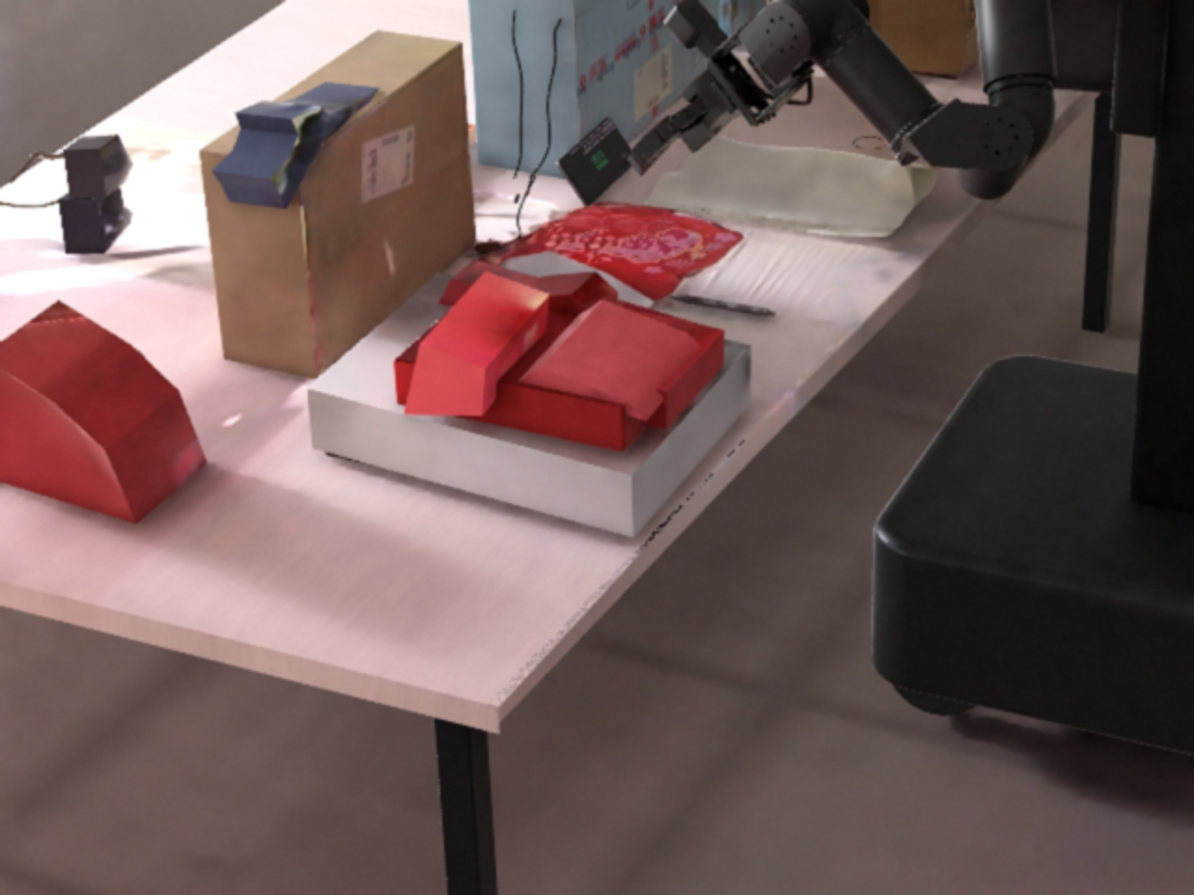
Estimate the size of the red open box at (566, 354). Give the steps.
True span ≈ 31.0 cm
Edges: (427, 330), (710, 380)
Span in pixels = √((710 - 427)² + (380 - 330)²) = 287 px
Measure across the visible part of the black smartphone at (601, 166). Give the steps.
True span ≈ 7.2 cm
Edges: (580, 141), (615, 182)
Span in pixels = √((615 - 580)² + (182 - 141)²) = 54 px
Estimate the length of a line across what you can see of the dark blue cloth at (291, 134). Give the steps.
True span ≈ 9.4 cm
Edges: (253, 104), (317, 154)
Span in pixels = √((317 - 253)² + (154 - 104)²) = 81 px
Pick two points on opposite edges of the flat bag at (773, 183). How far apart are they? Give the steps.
True span ≈ 32.4 cm
Edges: (679, 169), (915, 205)
Span in pixels = √((915 - 679)² + (205 - 169)²) = 239 px
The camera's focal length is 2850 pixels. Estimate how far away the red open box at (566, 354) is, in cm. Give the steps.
Distance = focal length · true span / span in pixels = 2850 · 31.0 / 287 = 307.8 cm
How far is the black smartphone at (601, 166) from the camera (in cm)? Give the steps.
Distance = focal length · true span / span in pixels = 2850 · 7.2 / 54 = 380.0 cm
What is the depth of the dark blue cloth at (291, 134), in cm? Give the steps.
Distance = focal length · true span / span in pixels = 2850 · 9.4 / 81 = 330.7 cm
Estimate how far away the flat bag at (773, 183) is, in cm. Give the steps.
Distance = focal length · true span / span in pixels = 2850 · 32.4 / 239 = 386.4 cm
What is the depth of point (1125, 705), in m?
3.694
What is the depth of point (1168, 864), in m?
3.645
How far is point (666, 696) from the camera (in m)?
4.007
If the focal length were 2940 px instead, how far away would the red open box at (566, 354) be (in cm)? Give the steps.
Distance = focal length · true span / span in pixels = 2940 · 31.0 / 287 = 317.6 cm
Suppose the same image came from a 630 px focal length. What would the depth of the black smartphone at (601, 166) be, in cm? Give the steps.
Distance = focal length · true span / span in pixels = 630 · 7.2 / 54 = 84.0 cm
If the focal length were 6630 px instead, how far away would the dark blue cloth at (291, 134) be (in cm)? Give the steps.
Distance = focal length · true span / span in pixels = 6630 · 9.4 / 81 = 769.4 cm
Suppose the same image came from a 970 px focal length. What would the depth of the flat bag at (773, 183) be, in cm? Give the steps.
Distance = focal length · true span / span in pixels = 970 · 32.4 / 239 = 131.5 cm
